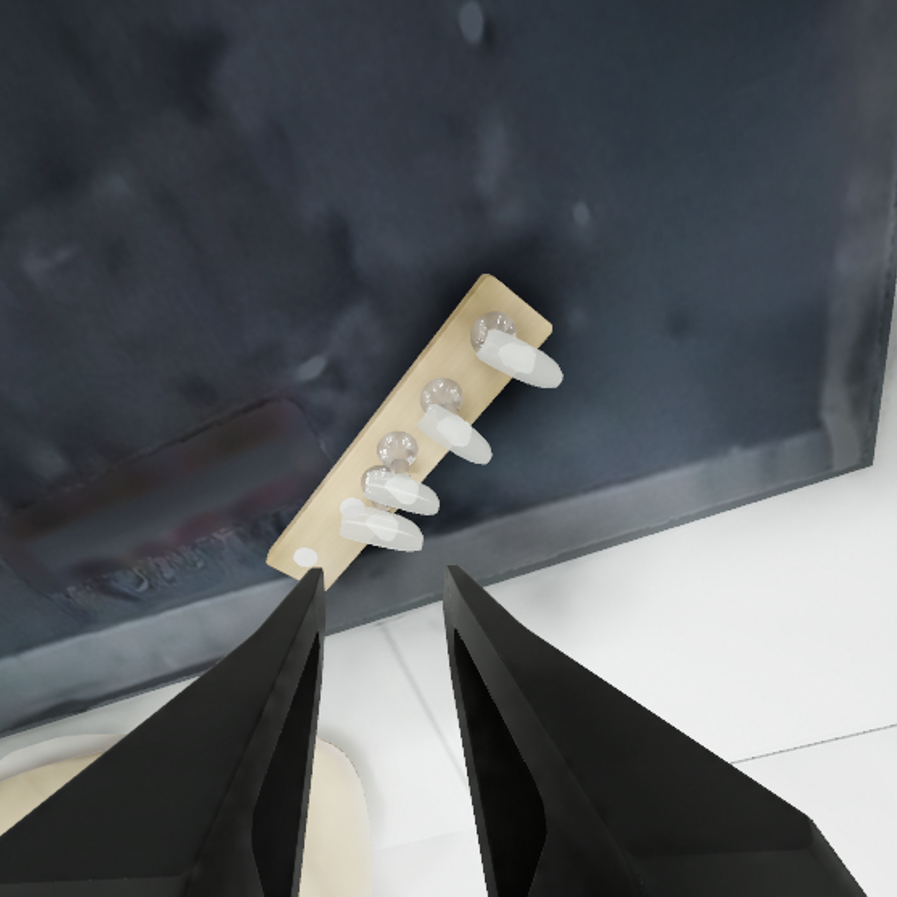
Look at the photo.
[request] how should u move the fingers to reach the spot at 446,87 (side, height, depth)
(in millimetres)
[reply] About 16 mm right, 107 mm up and 47 mm forward.
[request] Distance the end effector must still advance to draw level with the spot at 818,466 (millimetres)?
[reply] The spot at 818,466: 46 mm.
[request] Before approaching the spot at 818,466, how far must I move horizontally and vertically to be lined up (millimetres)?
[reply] 148 mm right and 6 mm up, then it's aligned.
